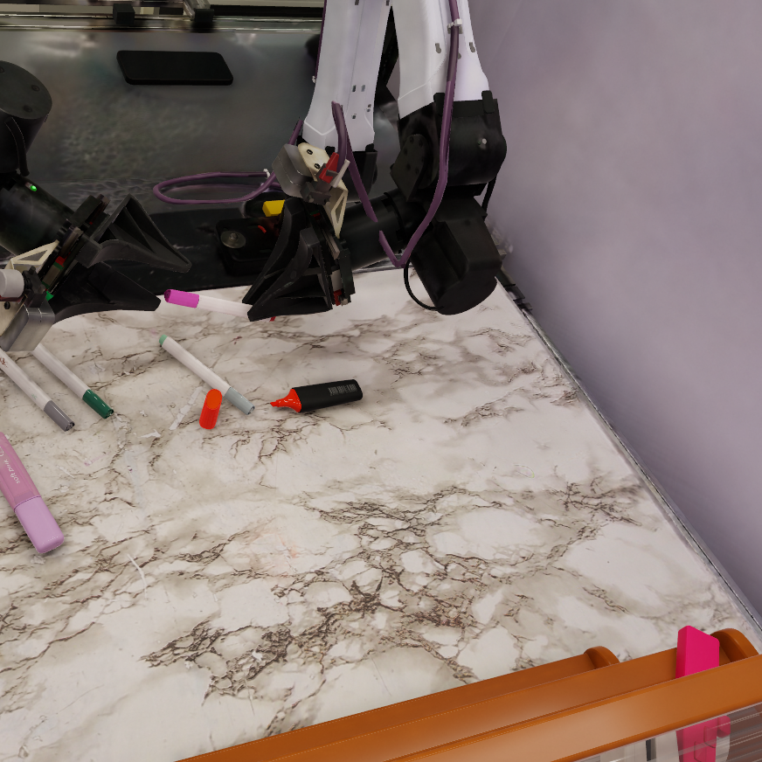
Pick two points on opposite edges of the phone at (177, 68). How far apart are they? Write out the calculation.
Actual span: about 16.2 cm
Opposite edges: (119, 67), (229, 69)
Apparent span = sqrt((229 - 119)^2 + (69 - 67)^2) = 110 px
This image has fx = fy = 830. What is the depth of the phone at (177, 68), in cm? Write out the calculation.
Depth = focal length * actual span / apparent span = 830 * 16.2 / 110 = 122.2 cm
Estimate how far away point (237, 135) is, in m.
1.130
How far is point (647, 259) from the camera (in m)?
0.901
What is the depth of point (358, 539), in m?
0.752
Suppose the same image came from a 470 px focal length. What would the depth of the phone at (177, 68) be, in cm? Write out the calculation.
Depth = focal length * actual span / apparent span = 470 * 16.2 / 110 = 69.2 cm
